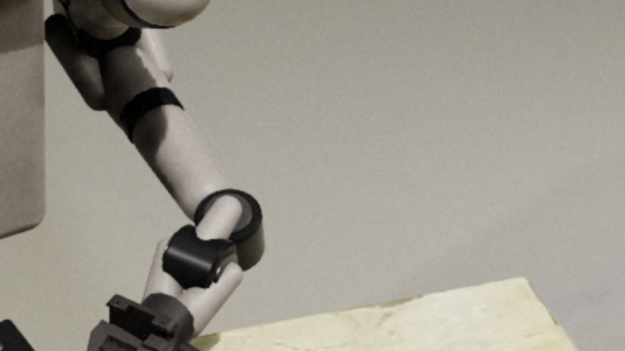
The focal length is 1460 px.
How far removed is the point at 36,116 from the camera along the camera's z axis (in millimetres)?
1284

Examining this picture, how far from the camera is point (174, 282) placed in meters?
1.31

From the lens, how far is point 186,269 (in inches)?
51.34

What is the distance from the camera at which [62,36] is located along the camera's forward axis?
146.0 cm

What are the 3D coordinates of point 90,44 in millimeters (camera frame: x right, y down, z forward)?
(-222, -132, 1453)

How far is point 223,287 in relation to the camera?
130.7 cm

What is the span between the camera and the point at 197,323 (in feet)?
4.26

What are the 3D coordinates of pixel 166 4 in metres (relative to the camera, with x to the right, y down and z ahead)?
(-0.123, -0.143, 1.217)

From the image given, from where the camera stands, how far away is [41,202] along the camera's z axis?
1.35 metres

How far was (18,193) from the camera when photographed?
1.32 meters

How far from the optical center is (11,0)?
1.20m

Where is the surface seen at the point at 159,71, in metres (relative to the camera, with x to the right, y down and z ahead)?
(-0.155, -0.105, 1.471)

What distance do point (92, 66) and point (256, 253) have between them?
26.5 cm
